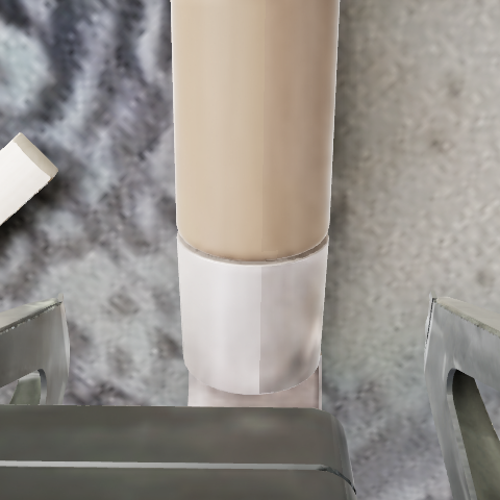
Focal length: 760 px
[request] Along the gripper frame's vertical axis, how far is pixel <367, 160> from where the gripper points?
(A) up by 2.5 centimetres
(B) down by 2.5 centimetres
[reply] A
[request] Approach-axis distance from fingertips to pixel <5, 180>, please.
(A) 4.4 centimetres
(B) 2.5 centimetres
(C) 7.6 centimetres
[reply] B
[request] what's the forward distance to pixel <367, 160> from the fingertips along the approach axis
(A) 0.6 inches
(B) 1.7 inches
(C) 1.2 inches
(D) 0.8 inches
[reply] C
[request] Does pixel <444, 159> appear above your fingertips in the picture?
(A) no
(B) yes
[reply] B
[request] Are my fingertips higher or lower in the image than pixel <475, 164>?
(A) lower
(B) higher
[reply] A
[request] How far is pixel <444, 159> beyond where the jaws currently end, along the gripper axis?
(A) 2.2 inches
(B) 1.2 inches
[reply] B
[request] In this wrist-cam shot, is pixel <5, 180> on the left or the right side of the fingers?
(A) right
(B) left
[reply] B
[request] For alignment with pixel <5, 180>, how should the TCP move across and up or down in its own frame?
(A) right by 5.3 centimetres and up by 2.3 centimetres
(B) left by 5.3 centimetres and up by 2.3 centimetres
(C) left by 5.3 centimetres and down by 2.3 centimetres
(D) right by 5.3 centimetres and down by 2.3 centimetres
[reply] B
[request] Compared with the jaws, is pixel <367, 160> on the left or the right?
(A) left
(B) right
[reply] B
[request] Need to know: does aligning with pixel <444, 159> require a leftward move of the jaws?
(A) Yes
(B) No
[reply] B
